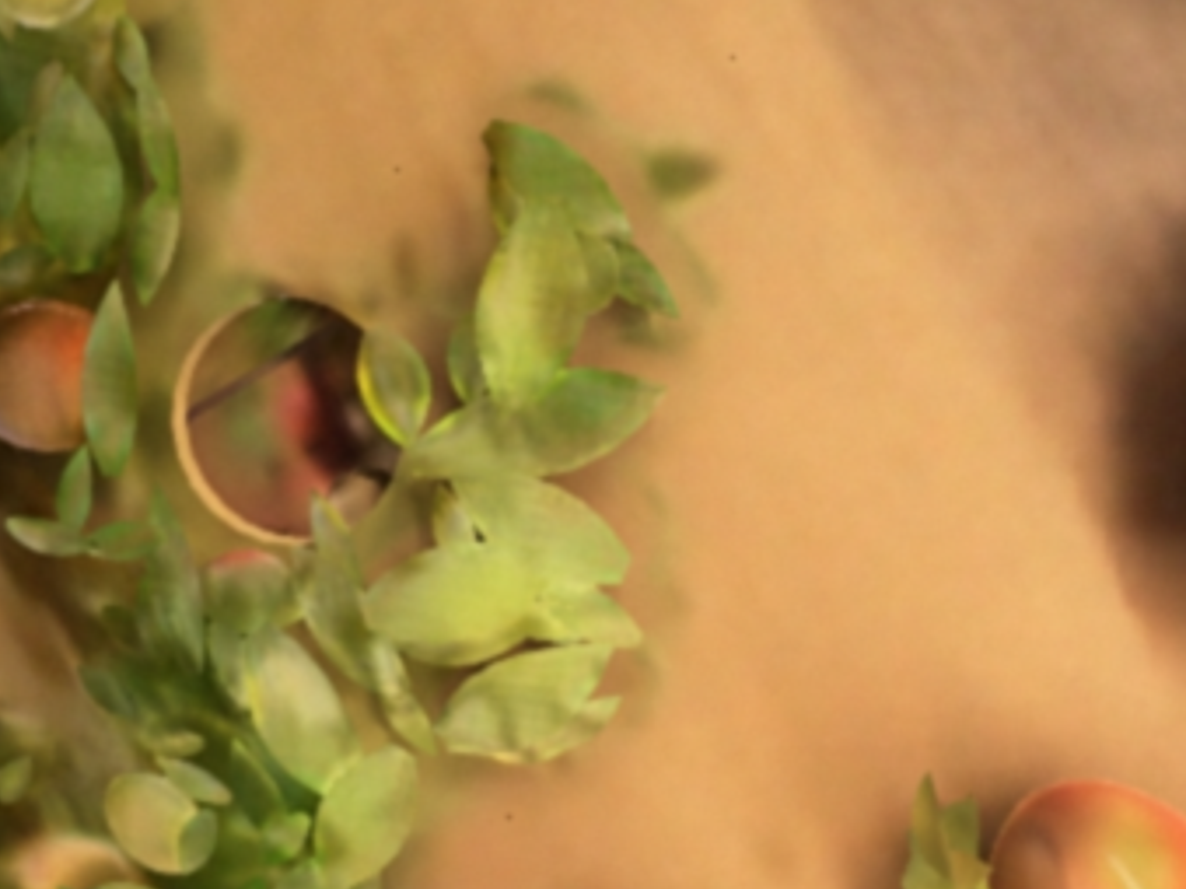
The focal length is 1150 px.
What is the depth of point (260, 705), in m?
0.091
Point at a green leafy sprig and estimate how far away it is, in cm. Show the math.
Location: (558, 232)
Edges: (445, 479), (614, 196)
Size in the image = √((614 - 445)² + (479 - 196)²) = 330 px
Physical size ≈ 2.7 cm
Depth = focal length · physical size / size in the image = 1150 · 2.7 / 330 = 9.4 cm
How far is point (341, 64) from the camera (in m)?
0.098
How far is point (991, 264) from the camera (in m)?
0.099
